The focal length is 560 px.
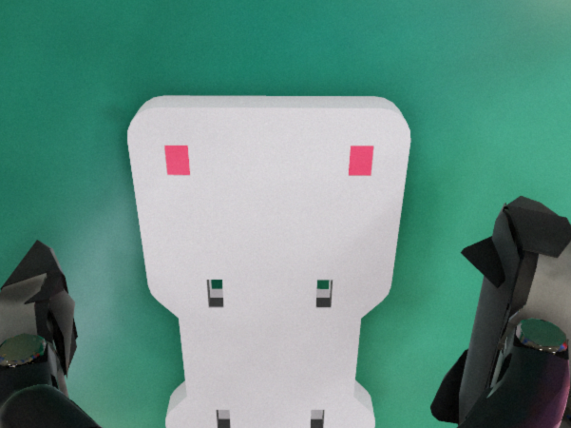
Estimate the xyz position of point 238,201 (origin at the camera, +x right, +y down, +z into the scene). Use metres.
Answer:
(-0.012, -0.003, 0.149)

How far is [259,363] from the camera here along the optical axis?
0.178 m

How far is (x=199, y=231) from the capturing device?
0.153 m

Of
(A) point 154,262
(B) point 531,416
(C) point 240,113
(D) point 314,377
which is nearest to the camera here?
(B) point 531,416

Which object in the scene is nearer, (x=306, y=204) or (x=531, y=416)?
(x=531, y=416)

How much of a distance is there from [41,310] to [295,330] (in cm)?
8.0

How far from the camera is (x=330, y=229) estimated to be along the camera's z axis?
0.504 feet

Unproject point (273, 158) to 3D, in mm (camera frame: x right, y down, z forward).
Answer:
(-3, -14, 143)

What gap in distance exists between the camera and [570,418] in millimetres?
93

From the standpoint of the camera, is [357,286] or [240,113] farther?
[357,286]

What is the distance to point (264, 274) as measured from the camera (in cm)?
16.1

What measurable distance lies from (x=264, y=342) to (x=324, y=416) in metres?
0.038

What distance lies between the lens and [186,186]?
14.7 cm

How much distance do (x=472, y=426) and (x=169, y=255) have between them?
102mm

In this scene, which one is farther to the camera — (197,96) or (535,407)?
(197,96)

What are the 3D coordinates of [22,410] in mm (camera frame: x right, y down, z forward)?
(-35, 26, 75)

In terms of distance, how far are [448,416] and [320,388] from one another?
5.2 cm

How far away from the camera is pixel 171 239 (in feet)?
0.507

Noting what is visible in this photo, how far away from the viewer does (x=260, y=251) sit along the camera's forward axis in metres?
0.157

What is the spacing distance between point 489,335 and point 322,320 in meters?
0.060

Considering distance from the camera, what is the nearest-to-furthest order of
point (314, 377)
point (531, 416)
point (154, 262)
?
1. point (531, 416)
2. point (154, 262)
3. point (314, 377)

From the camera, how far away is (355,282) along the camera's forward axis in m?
0.163
